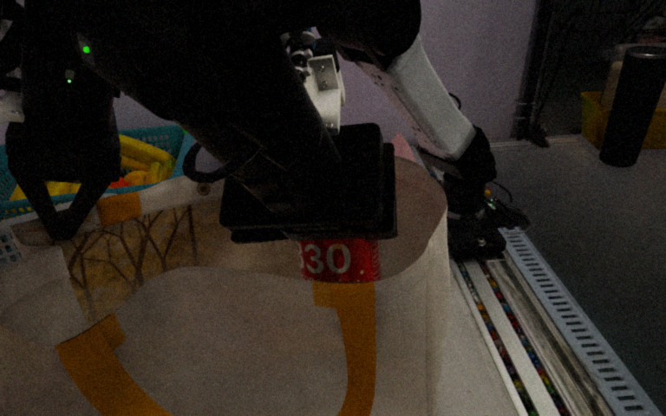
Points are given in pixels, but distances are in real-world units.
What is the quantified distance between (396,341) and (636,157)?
730 millimetres

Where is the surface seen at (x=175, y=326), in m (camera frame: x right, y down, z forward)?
(-0.109, 0.082, 0.309)

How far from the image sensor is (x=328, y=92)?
31.3 centimetres

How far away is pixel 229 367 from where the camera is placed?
0.349 meters

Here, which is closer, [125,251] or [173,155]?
[125,251]

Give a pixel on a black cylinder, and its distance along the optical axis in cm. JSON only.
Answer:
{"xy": [634, 99], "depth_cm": 76.3}

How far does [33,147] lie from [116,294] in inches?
6.90

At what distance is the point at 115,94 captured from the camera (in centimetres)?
32.7

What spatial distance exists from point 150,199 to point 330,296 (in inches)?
8.43

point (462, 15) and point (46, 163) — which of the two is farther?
point (462, 15)

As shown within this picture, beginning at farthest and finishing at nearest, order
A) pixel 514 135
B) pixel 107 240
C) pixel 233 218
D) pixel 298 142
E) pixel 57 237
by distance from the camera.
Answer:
1. pixel 514 135
2. pixel 107 240
3. pixel 57 237
4. pixel 233 218
5. pixel 298 142

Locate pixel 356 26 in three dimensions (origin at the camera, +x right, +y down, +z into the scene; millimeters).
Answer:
(22, -169, 414)

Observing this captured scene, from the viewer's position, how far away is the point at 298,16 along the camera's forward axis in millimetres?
179

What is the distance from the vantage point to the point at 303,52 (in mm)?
284

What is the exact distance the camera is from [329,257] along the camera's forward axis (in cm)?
33.1

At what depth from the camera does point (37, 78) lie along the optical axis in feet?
0.947

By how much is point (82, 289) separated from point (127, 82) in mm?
260

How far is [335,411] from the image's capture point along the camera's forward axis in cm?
38.4
